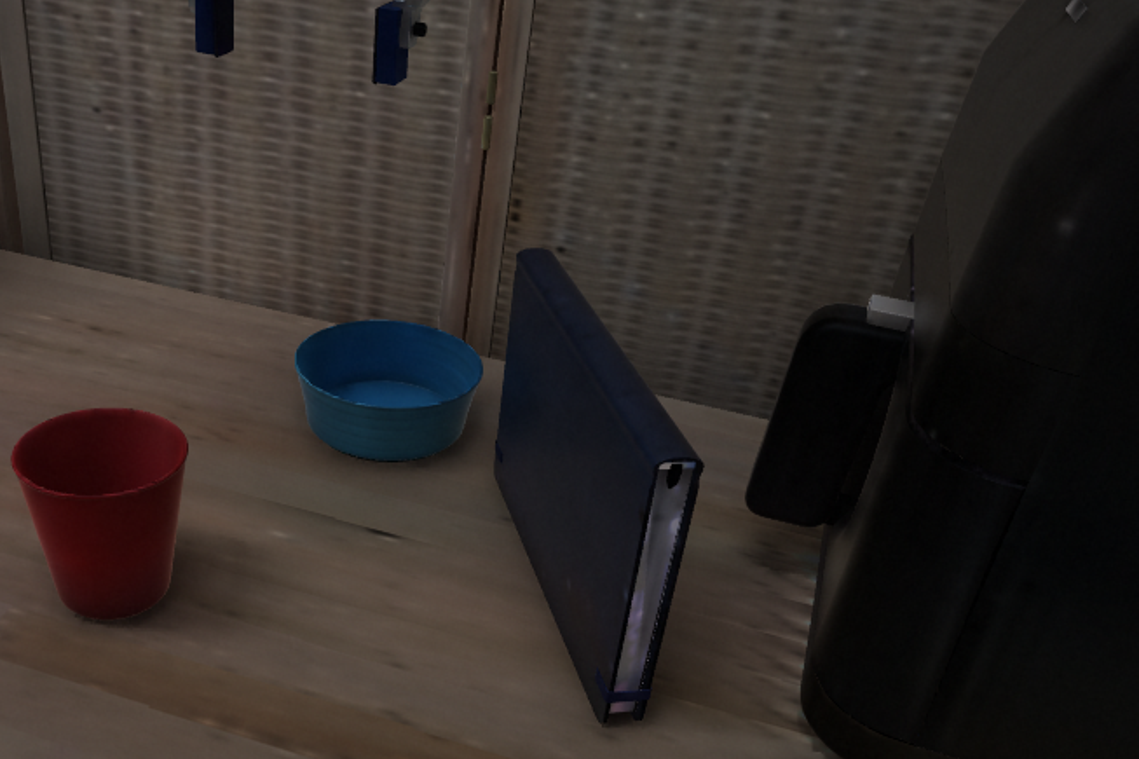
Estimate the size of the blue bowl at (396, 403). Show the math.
Physical span: about 10.5 cm
Opposite edges: (301, 390), (475, 390)
Span in pixels = 475 - 301 = 174 px
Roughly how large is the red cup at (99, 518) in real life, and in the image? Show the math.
Physical span: about 10.2 cm
Opposite edges: (99, 408), (99, 618)
Span in pixels = 618 - 408 = 210 px
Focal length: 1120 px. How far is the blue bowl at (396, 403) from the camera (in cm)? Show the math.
Depth = focal length * physical span / span in pixels = 1120 * 10.5 / 174 = 67.6 cm
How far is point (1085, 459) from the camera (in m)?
0.388
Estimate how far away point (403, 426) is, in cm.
65.9
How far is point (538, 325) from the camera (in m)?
0.574
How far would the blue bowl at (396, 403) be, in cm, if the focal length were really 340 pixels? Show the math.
Depth = focal length * physical span / span in pixels = 340 * 10.5 / 174 = 20.5 cm
